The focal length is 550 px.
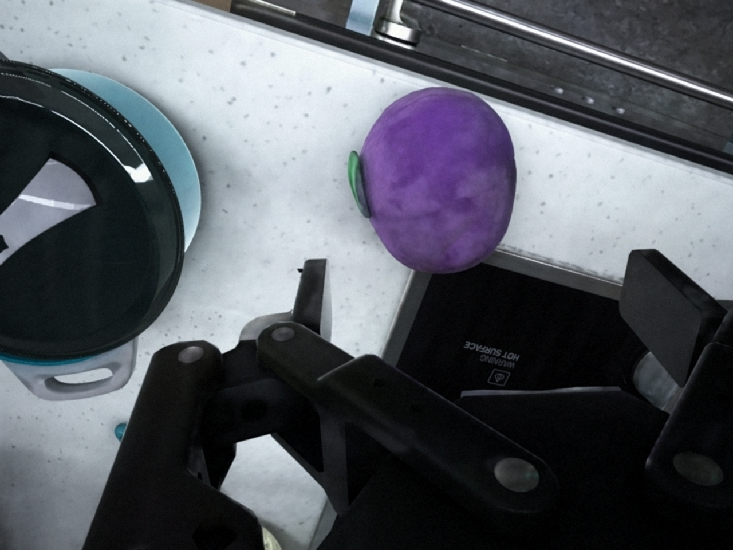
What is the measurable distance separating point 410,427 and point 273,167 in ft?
0.706

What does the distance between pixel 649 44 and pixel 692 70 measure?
0.106 metres

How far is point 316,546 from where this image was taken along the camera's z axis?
398 millimetres

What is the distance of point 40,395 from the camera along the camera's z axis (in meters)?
0.237

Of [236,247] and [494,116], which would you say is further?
[236,247]

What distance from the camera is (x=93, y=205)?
0.621 feet

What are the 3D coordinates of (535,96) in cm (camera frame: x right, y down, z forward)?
(12.2, -12.9, 39.6)

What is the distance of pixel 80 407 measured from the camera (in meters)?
0.344

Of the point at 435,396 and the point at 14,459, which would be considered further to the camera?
the point at 14,459

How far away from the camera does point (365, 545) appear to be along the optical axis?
0.244ft

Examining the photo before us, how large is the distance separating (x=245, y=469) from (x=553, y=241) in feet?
0.807

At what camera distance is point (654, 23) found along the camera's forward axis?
1.054 m

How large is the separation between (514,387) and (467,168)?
17.0 centimetres

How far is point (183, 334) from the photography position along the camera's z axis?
1.054 feet

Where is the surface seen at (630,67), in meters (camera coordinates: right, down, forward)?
(0.256, -0.201, 0.534)

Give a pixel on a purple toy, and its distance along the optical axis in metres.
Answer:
(437, 148), 0.213 metres

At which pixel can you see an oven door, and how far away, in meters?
[647,69], 0.535 meters

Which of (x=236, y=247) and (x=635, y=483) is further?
(x=236, y=247)

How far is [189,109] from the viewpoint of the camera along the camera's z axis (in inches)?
10.40
